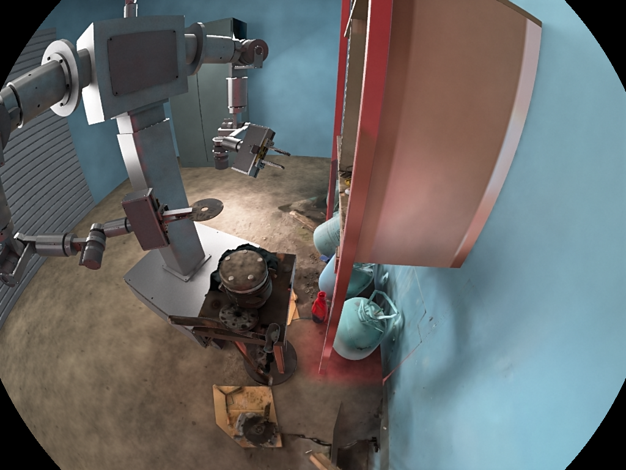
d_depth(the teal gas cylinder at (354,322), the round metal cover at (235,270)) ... 355 millimetres
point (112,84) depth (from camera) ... 370 millimetres
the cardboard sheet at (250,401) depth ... 882 millimetres
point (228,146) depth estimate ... 745 millimetres
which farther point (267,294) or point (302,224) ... Point (302,224)
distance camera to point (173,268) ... 923 millimetres
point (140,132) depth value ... 531 millimetres
